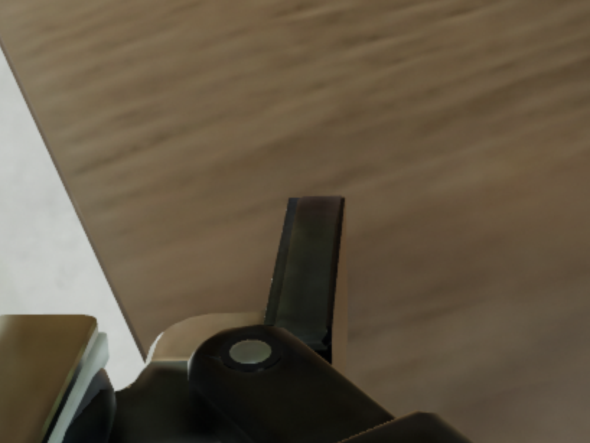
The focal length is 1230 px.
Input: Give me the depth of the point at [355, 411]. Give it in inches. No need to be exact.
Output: 4in
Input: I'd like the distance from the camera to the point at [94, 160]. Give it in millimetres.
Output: 211mm
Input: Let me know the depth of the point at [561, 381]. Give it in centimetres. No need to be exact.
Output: 22cm
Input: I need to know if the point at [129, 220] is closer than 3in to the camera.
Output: Nope
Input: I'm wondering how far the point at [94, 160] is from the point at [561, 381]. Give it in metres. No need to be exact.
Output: 0.09m
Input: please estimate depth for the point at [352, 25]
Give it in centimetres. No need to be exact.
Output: 20cm
